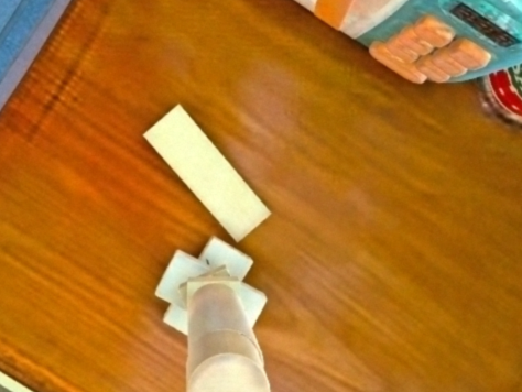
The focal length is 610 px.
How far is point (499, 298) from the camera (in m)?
0.40
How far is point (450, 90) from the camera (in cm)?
39.3
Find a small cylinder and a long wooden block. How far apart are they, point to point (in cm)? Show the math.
Small cylinder: pixel (218, 361), depth ≈ 21.1 cm
Long wooden block: pixel (220, 202), depth ≈ 38.4 cm
Gap in the image plane ≈ 5.4 cm
Depth gap = 38.4 - 21.1 = 17.3 cm
Total distance = √(gap in the image plane² + depth gap²) = √(5.4² + 17.3²) = 18.1 cm
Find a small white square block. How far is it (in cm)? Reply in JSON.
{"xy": [236, 283], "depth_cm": 33.4}
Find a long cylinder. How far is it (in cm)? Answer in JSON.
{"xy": [206, 314], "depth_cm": 27.2}
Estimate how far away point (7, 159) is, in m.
0.38
